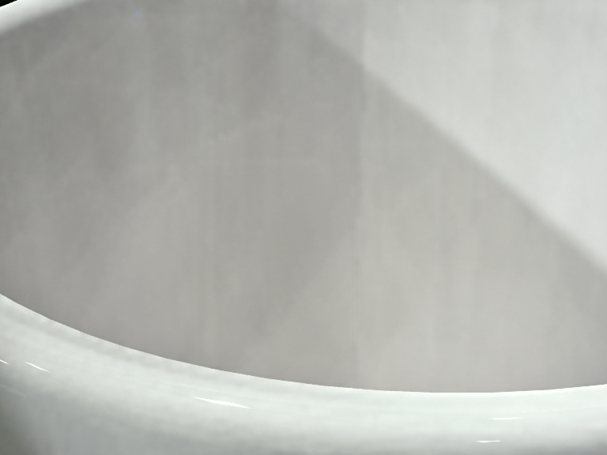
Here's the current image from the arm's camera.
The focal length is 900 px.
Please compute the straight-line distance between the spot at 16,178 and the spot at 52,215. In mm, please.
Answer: I get 8 millimetres.
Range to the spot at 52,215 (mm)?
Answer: Close to 96 millimetres.
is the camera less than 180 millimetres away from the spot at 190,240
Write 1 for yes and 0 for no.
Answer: 1
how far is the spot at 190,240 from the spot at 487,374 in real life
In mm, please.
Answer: roughly 48 millimetres
